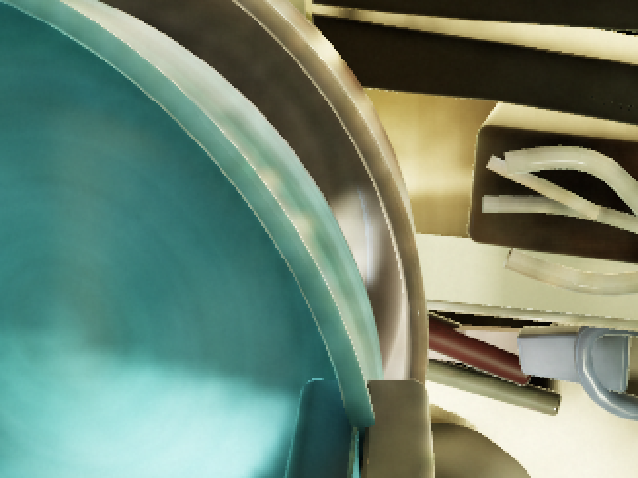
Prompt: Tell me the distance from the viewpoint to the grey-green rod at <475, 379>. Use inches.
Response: It's roughly 16.8 in from the lens.

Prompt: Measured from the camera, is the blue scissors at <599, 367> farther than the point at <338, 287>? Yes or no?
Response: yes

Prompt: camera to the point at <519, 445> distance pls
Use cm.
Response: About 44.2 cm from the camera.

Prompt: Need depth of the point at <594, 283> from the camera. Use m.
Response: 0.364 m or so.

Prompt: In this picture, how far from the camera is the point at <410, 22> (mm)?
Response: 374 mm from the camera.

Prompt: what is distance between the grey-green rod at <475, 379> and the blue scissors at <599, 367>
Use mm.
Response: Just about 43 mm.

